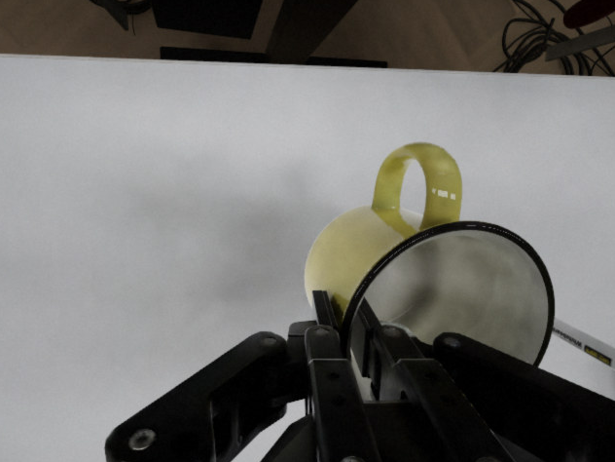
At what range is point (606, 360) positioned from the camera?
27.2cm

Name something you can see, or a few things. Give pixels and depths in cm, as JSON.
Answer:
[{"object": "white marker", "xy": [602, 349], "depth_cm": 27.6}]

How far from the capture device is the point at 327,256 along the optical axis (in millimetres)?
180

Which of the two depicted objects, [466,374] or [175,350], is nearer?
[466,374]

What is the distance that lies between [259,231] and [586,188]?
30.8 cm

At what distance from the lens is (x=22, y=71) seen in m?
0.217

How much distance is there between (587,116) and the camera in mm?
319

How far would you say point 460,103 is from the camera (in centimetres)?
29.1

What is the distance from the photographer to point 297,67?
0.839 feet

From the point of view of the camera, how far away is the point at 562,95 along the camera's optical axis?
12.18 inches

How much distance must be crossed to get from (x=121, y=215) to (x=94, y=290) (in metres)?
0.065

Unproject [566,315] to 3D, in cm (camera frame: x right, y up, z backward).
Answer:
(26.4, -8.6, -36.9)

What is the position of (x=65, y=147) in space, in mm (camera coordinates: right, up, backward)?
(-175, 60, -233)

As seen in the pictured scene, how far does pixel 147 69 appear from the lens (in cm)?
23.3

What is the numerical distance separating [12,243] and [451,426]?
0.989ft

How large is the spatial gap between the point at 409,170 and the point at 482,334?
155 millimetres

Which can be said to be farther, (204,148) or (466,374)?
(204,148)

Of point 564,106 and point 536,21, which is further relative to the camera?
point 536,21
